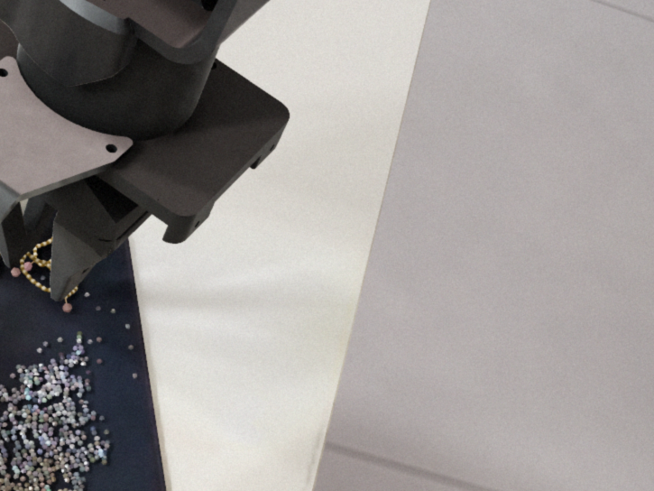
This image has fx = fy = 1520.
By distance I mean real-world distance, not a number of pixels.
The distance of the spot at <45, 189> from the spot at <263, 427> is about 156 mm.
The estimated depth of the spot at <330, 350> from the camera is 576 mm.
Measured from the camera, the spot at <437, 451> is 1457 mm away.
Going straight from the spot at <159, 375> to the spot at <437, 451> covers 941 mm.
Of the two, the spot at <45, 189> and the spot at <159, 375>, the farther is the spot at <159, 375>.
